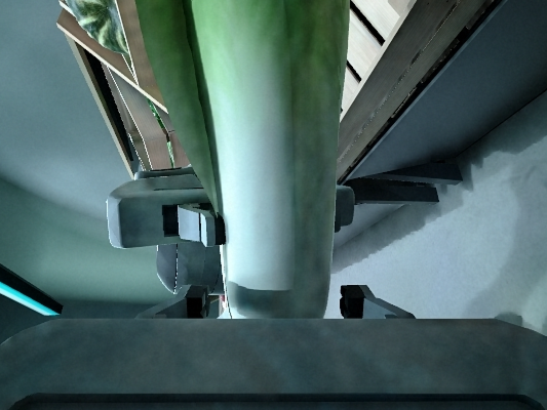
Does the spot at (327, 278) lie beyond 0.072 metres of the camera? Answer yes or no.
yes
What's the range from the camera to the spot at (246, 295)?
0.160 metres
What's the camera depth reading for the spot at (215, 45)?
0.144 metres
